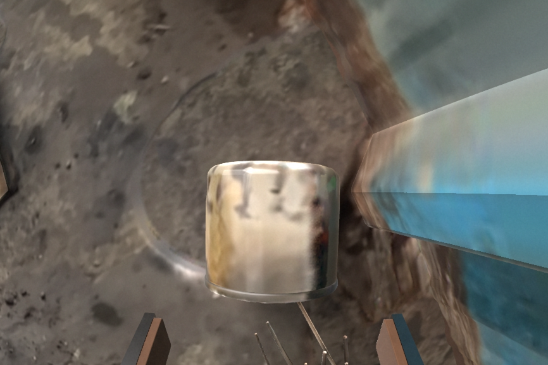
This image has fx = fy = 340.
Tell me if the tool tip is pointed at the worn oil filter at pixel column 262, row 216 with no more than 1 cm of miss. no
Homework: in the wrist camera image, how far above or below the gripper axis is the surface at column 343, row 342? 2.6 cm down
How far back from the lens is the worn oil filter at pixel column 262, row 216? about 13.5 cm
